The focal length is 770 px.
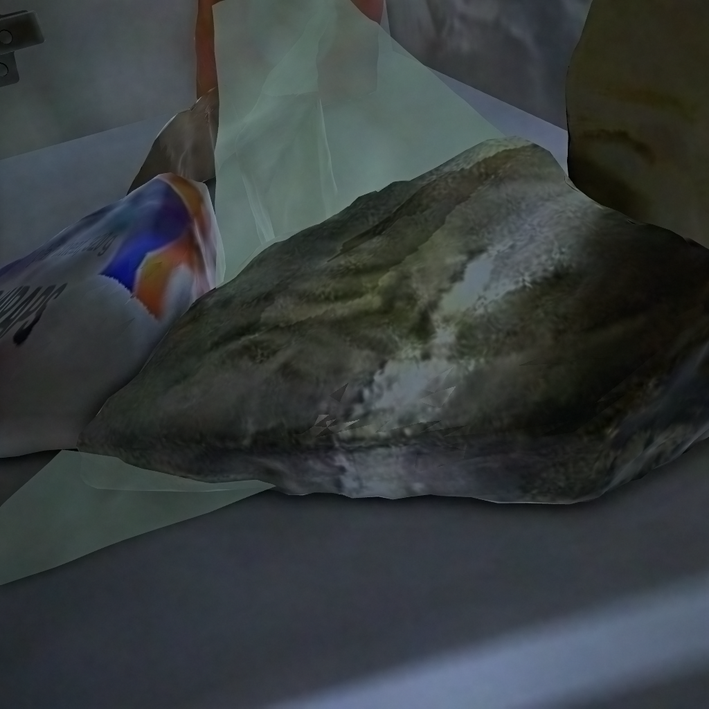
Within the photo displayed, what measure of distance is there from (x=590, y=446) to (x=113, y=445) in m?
0.109

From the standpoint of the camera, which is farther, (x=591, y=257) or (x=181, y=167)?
(x=181, y=167)

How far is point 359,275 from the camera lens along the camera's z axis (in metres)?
0.184

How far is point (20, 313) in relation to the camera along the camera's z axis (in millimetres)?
218

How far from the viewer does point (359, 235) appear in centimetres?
19.4

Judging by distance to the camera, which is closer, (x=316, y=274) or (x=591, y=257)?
(x=591, y=257)

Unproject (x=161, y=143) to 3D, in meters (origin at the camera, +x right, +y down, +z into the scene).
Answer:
(-0.080, -0.087, 0.319)

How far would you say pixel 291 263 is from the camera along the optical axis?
19.8cm

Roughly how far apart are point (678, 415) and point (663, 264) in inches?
1.24

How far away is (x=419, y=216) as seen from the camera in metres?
0.189

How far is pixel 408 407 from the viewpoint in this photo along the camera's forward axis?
0.535ft

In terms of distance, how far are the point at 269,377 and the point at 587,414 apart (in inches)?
2.76

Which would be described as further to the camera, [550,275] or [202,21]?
[202,21]

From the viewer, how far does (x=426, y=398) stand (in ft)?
0.535

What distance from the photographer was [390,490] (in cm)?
17.2

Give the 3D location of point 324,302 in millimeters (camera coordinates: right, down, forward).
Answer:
(-7, -12, 184)

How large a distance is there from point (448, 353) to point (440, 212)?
4.0 centimetres

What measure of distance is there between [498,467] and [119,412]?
9.2 centimetres

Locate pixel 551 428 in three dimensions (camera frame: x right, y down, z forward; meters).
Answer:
(0.039, 0.015, 0.153)

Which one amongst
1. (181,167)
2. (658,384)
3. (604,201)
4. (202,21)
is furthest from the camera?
(202,21)

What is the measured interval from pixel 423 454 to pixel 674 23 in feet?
0.384

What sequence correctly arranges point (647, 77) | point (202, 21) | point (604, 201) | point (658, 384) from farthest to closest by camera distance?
point (202, 21), point (604, 201), point (647, 77), point (658, 384)

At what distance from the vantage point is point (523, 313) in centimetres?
16.3
